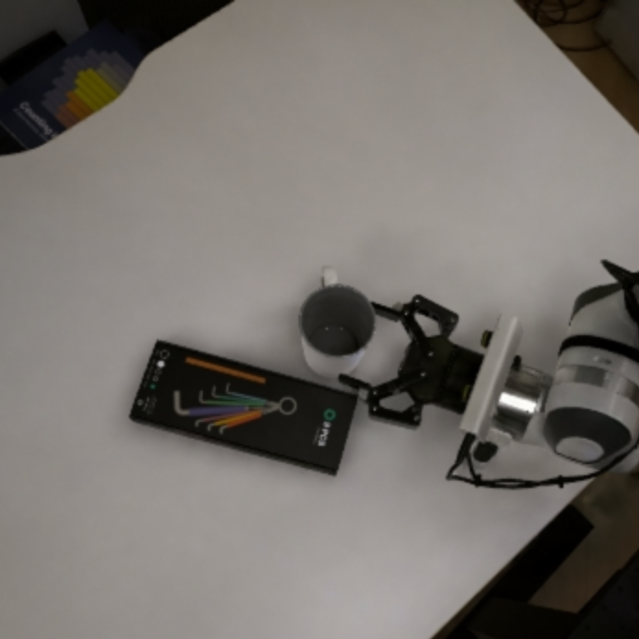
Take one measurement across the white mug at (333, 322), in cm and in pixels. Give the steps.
True span: about 8.3 cm
Endpoints: (302, 306), (369, 342)
Span in pixels = sqrt((369 - 302)^2 + (342 - 306)^2) = 76 px
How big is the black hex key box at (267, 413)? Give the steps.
True span: about 24.4 cm
Endpoints: (141, 379), (347, 436)
Span in pixels = sqrt((347 - 141)^2 + (436 - 379)^2) = 214 px
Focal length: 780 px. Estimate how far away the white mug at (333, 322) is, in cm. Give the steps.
Distance from the camera = focal length * true span / span in pixels = 780 * 8.3 / 76 = 85.2 cm
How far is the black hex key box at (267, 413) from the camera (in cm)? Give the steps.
Distance from the camera = focal length * true span / span in pixels = 780 * 24.4 / 214 = 88.9 cm
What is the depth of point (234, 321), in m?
0.966
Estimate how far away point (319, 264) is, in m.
1.001
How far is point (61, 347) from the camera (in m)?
0.924
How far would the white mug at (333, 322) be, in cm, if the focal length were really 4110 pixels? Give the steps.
Distance from the camera = focal length * true span / span in pixels = 4110 * 8.3 / 76 = 448.9 cm
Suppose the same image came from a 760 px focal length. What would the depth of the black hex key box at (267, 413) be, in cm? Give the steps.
Distance from the camera = focal length * true span / span in pixels = 760 * 24.4 / 214 = 86.7 cm
